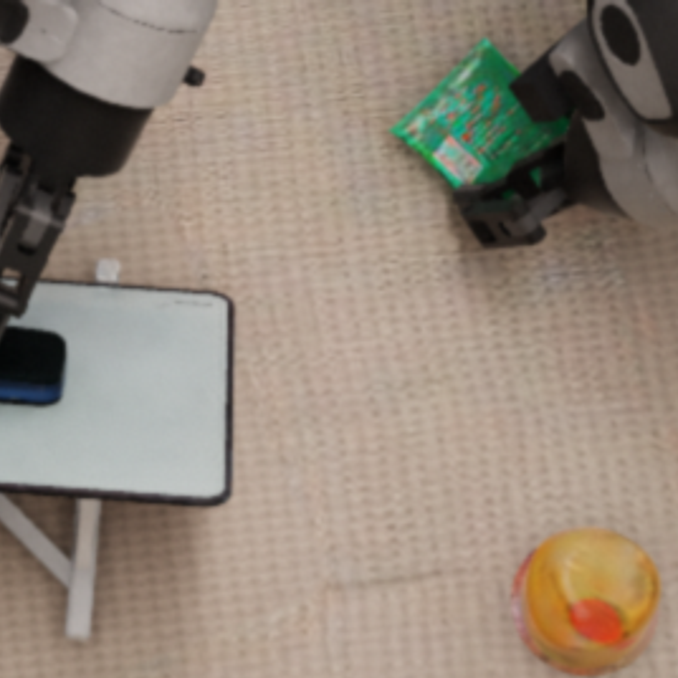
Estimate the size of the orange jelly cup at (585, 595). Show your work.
Actual size ≈ 8.5 cm
Edge pixels: (585, 526), (585, 675)
Size in pixels = 675 - 526 = 149 px
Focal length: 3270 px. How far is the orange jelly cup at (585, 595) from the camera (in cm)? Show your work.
Depth = focal length × actual size / size in pixels = 3270 × 8.5 / 149 = 186.5 cm
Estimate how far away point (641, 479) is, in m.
1.85
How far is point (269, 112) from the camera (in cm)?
192.4
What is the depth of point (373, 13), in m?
1.95
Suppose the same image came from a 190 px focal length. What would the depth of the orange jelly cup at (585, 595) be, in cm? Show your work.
Depth = focal length × actual size / size in pixels = 190 × 8.5 / 149 = 10.8 cm
